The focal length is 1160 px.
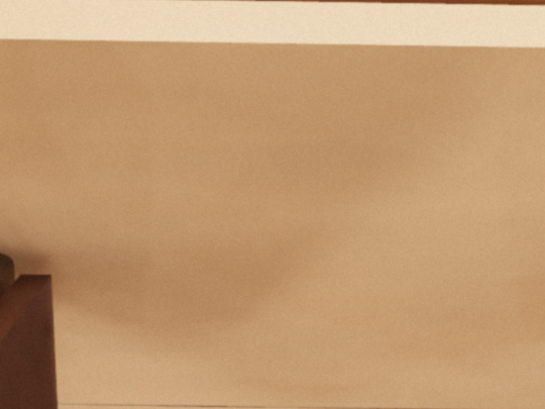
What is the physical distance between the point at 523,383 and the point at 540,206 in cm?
4.0

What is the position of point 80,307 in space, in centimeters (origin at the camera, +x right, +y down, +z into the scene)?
(-1.4, 0.8, 8.7)

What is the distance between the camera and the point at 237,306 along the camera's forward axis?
86mm

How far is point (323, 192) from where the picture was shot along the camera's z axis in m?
0.067

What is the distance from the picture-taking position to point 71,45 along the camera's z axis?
0.053 m

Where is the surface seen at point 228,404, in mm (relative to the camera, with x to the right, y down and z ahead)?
(-4, 19, 113)

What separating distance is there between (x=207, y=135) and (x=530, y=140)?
1.7 centimetres

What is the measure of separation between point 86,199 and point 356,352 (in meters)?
0.035

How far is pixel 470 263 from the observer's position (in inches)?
3.00

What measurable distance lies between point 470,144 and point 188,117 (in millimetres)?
15

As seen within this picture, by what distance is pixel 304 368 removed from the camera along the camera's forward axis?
101 millimetres

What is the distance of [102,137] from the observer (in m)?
0.061

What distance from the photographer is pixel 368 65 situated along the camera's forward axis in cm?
5.3

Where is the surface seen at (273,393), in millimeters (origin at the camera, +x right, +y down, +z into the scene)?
(0, 18, 109)

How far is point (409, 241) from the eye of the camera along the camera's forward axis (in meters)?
0.073

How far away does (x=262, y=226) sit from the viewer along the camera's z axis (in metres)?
0.071

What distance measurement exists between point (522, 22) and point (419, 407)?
0.219ft

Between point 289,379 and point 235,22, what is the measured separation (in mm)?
57
